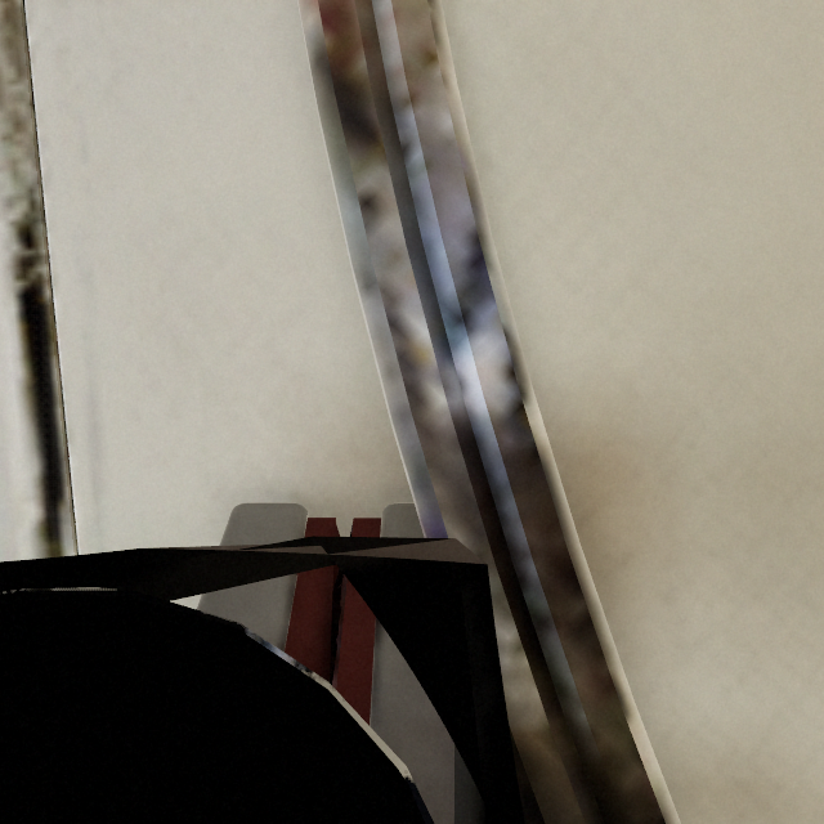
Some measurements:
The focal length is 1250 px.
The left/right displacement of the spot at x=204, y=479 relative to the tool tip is 14 millimeters to the left.
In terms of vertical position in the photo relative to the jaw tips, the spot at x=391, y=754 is further down.
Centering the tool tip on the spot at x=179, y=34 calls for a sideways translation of 16 millimeters to the left.
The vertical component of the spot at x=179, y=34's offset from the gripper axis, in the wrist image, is 37 millimeters up.
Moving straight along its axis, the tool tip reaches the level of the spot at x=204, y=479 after 19 millimeters.
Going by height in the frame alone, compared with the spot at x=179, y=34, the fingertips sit lower.
